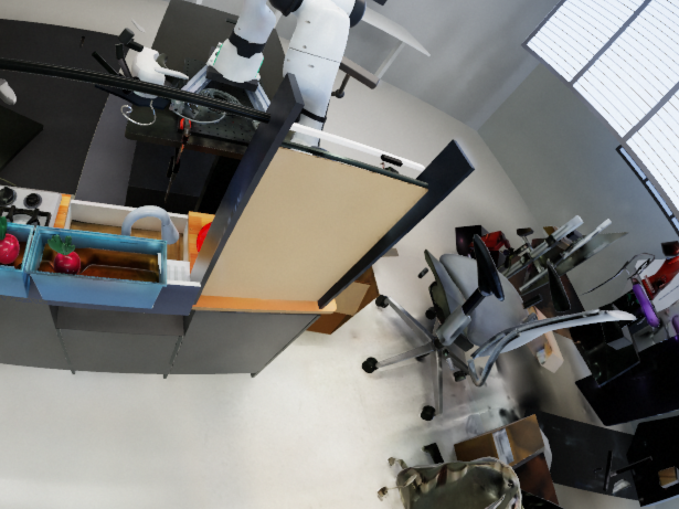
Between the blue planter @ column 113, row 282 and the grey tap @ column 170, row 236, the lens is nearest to the blue planter.
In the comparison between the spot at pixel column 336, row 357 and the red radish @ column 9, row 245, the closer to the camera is the red radish @ column 9, row 245.
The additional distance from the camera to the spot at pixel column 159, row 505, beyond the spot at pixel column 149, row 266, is 9.9 inches.
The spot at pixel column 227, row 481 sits 41.2 inches from the camera.
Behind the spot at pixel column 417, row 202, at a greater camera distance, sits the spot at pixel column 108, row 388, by 12.4 inches.
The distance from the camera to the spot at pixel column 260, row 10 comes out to 34.0 inches.
